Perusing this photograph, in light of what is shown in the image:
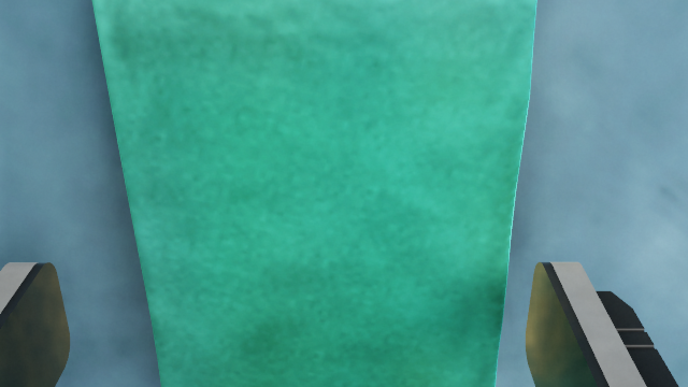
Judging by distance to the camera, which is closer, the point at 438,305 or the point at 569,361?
the point at 569,361

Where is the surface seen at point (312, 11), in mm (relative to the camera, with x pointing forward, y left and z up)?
(110, 5, 27)

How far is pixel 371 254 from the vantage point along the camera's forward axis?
0.422ft

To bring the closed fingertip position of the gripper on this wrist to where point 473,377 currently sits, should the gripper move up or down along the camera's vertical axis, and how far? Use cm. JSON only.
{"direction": "down", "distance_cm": 1.8}

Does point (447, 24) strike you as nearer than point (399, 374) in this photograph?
Yes

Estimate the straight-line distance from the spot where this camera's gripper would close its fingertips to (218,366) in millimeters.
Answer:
22

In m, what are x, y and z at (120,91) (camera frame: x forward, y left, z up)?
(0.115, 0.035, 0.016)

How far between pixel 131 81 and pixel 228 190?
2.4 cm

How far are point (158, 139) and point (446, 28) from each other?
49mm

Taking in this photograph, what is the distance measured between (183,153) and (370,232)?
0.113ft

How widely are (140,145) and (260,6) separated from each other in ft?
0.101

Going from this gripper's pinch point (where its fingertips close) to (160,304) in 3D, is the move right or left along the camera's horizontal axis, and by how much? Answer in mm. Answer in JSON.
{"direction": "left", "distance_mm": 25}

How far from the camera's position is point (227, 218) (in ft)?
0.412

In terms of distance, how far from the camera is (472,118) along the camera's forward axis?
0.384ft

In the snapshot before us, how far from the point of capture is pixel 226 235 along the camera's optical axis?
0.127 metres

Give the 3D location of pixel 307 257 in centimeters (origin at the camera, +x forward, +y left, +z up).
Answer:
(12.9, 0.6, -1.1)

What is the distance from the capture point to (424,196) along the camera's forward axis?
123mm

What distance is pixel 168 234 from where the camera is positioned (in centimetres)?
12.7

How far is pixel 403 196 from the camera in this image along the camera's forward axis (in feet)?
0.405

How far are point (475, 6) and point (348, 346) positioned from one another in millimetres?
66

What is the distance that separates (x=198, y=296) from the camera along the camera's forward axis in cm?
13.3

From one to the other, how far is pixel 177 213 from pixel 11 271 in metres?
0.029

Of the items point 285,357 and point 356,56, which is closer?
point 356,56

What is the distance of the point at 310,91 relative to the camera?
115mm

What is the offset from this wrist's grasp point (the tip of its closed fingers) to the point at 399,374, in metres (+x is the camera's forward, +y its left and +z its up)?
(0.002, -0.019, -0.017)
